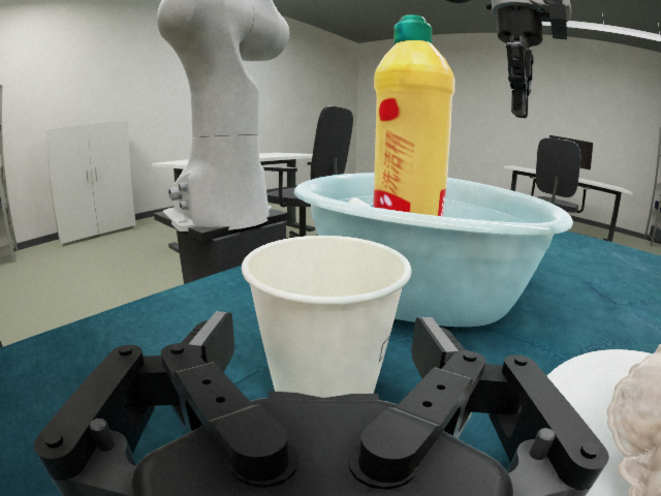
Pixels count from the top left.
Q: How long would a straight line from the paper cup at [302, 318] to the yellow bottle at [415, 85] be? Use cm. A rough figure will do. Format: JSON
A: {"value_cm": 17}
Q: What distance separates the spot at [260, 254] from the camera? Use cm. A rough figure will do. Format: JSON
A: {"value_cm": 16}
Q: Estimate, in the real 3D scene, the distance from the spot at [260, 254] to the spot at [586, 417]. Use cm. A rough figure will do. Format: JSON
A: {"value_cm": 20}
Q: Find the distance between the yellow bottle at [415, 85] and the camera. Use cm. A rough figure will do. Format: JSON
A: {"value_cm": 20}
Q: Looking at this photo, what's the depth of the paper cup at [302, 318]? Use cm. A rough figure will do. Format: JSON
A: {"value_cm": 12}
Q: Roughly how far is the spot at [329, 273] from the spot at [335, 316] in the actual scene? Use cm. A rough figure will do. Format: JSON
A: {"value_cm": 7}
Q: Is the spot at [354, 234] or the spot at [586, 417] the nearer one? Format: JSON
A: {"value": "spot at [586, 417]"}
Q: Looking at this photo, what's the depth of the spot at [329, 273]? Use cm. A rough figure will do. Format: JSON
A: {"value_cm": 18}
